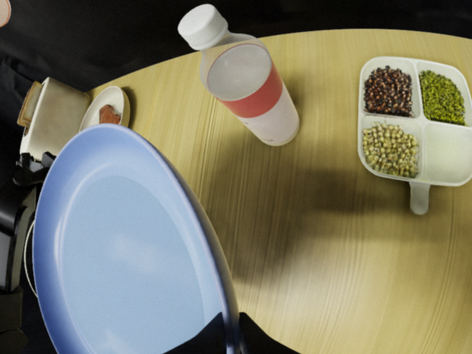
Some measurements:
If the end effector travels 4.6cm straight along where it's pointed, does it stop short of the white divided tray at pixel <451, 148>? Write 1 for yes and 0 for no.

1

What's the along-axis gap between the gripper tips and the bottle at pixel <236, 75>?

That'd be 0.073m.

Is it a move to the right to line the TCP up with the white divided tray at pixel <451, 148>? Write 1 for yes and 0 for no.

1

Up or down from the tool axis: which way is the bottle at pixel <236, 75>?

You'd move up.

